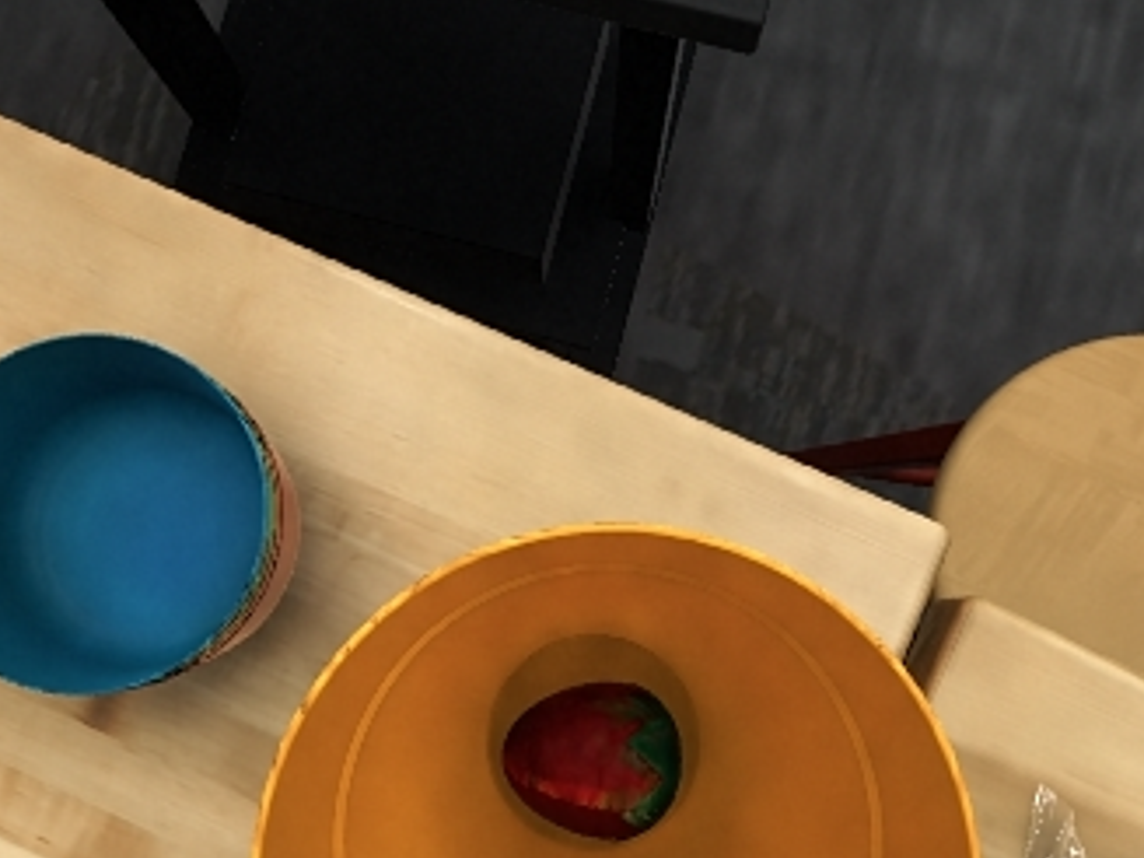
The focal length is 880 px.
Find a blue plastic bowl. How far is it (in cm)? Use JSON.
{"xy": [40, 467], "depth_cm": 32.8}
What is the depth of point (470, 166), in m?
1.163
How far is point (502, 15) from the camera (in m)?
1.180
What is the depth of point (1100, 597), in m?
0.582
